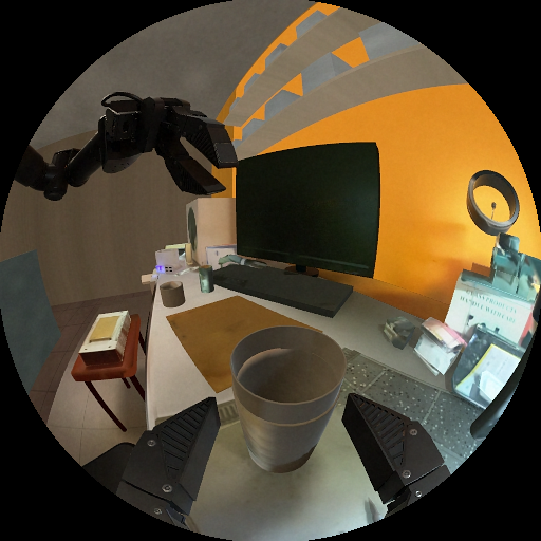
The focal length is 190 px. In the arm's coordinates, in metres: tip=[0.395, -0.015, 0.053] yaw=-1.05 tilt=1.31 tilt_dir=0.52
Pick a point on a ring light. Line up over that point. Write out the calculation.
Ring light: pixel (470, 198)
Where the gripper would land: (279, 435)
Error right in the picture ≈ 0.312 m
Error up in the picture ≈ 0.107 m
Picture right, in the arm's axes = (cos(yaw), sin(yaw)) = (cos(-1.05), sin(-1.05)) = (0.498, -0.867)
Picture up, in the arm's axes = (-sin(yaw), cos(yaw)) = (0.867, 0.498)
Move = error right * picture right + error up * picture up = 0.312 * (0.498, -0.867) + 0.107 * (0.867, 0.498) = (0.248, -0.217) m
New position = tip + move = (0.395, -0.015) + (0.248, -0.217) = (0.643, -0.232) m
Length of the move = sqrt(0.248^2 + (-0.217)^2) = 0.330 m
Lined up before the move (within 0.02 m)? 0.330 >= 0.02, so no
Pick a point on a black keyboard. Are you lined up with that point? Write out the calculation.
Black keyboard: pixel (303, 286)
Where the gripper would land: (279, 435)
Error right in the picture ≈ 0.077 m
Error up in the picture ≈ 0.362 m
Picture right, in the arm's axes = (cos(yaw), sin(yaw)) = (cos(-1.05), sin(-1.05)) = (0.498, -0.867)
Picture up, in the arm's axes = (-sin(yaw), cos(yaw)) = (0.867, 0.498)
Move = error right * picture right + error up * picture up = 0.077 * (0.498, -0.867) + 0.362 * (0.867, 0.498) = (0.352, 0.114) m
New position = tip + move = (0.395, -0.015) + (0.352, 0.114) = (0.747, 0.099) m
Length of the move = sqrt(0.352^2 + 0.114^2) = 0.370 m
Lined up (within 0.02 m)? 0.370 >= 0.02, so no
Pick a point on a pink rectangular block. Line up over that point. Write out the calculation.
Pink rectangular block: pixel (452, 344)
Where the gripper would land: (279, 435)
Error right in the picture ≈ 0.259 m
Error up in the picture ≈ 0.050 m
Picture right, in the arm's axes = (cos(yaw), sin(yaw)) = (cos(-1.05), sin(-1.05)) = (0.498, -0.867)
Picture up, in the arm's axes = (-sin(yaw), cos(yaw)) = (0.867, 0.498)
Move = error right * picture right + error up * picture up = 0.259 * (0.498, -0.867) + 0.050 * (0.867, 0.498) = (0.172, -0.200) m
New position = tip + move = (0.395, -0.015) + (0.172, -0.200) = (0.567, -0.215) m
Length of the move = sqrt(0.172^2 + (-0.200)^2) = 0.264 m
Lined up before the move (within 0.02 m)? 0.264 >= 0.02, so no
